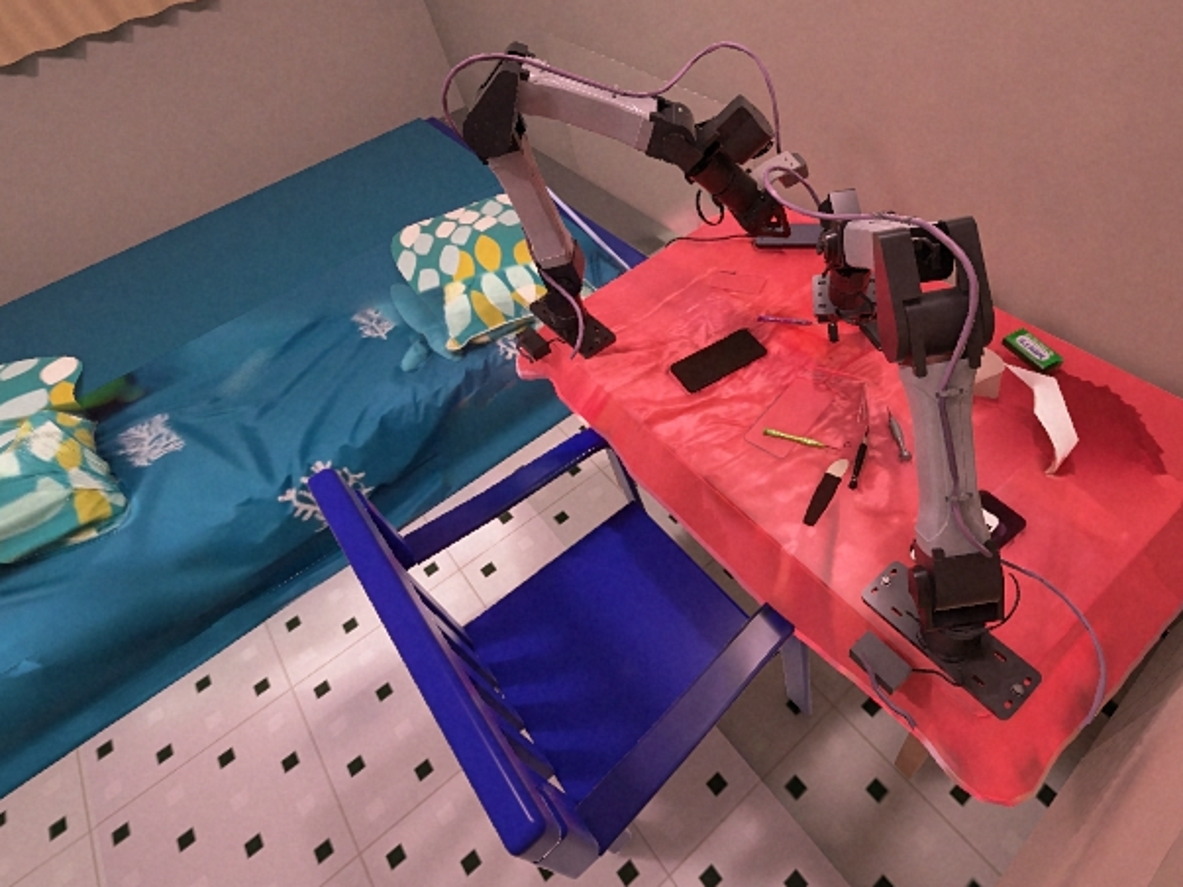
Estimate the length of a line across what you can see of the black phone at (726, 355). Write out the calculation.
Actual size ≈ 16.0 cm
Edges: (679, 381), (757, 339)
Apparent size = √((757 - 679)² + (381 - 339)²) = 89 px
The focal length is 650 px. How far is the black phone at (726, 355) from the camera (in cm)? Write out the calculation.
Distance = focal length × actual size / apparent size = 650 × 16.0 / 89 = 116.9 cm
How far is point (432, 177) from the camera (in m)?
2.213
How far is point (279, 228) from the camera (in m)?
2.128
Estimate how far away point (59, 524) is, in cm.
137.9
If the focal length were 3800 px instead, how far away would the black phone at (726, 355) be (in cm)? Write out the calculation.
Distance = focal length × actual size / apparent size = 3800 × 16.0 / 89 = 683.1 cm
